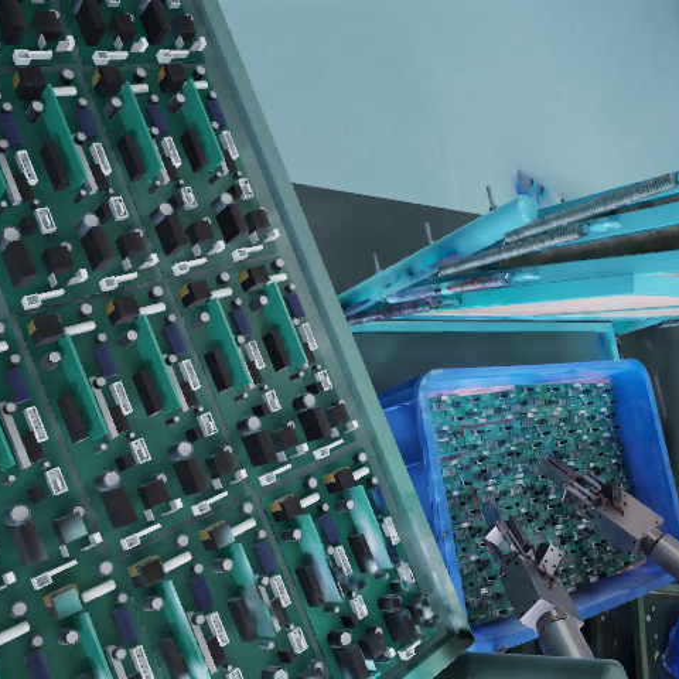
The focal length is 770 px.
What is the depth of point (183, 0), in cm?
73.3
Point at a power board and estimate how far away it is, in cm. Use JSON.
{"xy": [354, 596], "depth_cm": 66.9}
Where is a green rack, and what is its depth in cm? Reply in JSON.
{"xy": [415, 534], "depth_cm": 72.7}
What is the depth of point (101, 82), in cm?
63.8
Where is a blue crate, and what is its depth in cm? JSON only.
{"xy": [676, 652], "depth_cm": 168.2}
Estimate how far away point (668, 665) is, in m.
1.695
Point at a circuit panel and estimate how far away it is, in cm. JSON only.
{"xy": [604, 446], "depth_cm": 154.0}
